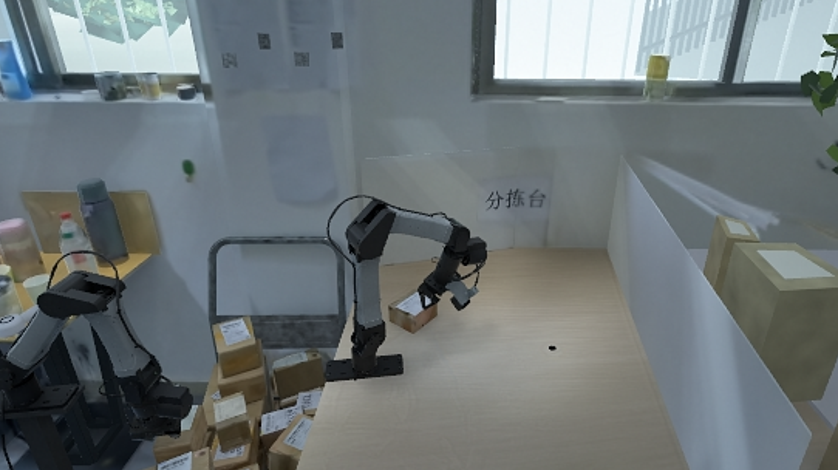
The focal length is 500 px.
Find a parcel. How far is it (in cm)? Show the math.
Location: (241, 342)
Edge pixels: (230, 320), (242, 372)
Size in pixels = sqrt((242 - 230)**2 + (372 - 320)**2) = 53 px
True size ~ 18.3 cm
Distance from the camera = focal length * true size / size in pixels = 500 * 18.3 / 53 = 172.6 cm
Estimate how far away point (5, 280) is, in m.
1.490
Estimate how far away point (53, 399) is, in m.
1.192
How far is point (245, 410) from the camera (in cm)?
145.5
